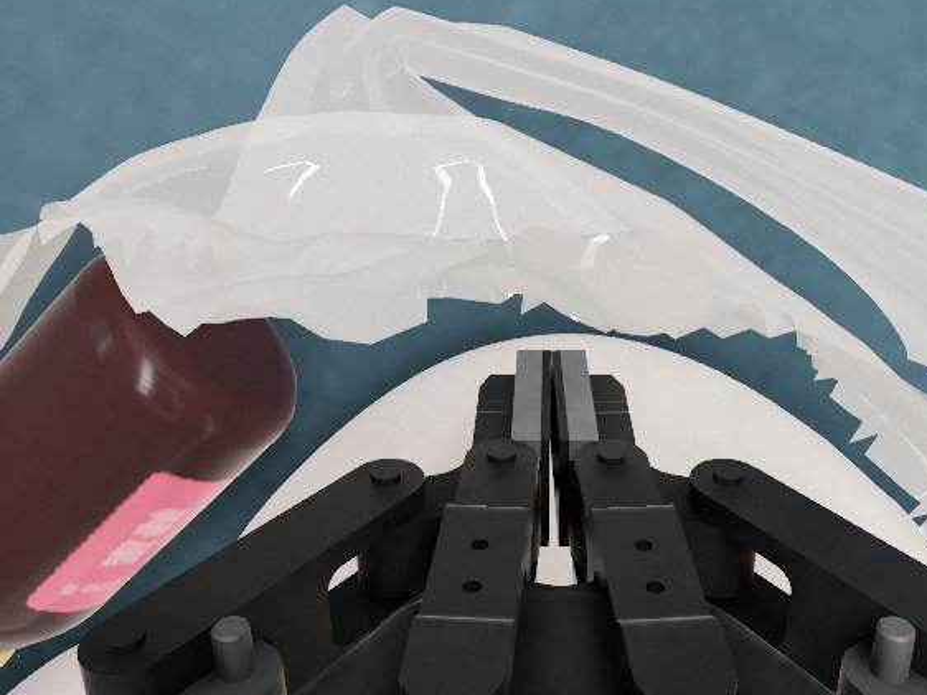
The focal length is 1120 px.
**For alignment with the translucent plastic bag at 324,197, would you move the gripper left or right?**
Hmm, left.

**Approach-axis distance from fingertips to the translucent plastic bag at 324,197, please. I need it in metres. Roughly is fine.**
I'd say 0.02 metres.

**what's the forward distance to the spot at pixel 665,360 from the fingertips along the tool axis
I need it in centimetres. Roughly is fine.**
About 4 centimetres, forward only.

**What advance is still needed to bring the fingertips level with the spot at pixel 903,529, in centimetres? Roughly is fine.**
3 centimetres along the approach axis.

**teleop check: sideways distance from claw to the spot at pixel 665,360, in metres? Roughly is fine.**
It's 0.03 metres right.

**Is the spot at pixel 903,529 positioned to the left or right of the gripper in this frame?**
Confirmed: right.

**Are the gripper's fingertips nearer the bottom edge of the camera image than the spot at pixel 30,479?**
No.

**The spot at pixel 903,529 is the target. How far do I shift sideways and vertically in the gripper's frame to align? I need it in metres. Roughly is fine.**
The gripper should go 0.08 metres right and 0.05 metres down.

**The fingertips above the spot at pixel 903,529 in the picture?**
Yes.

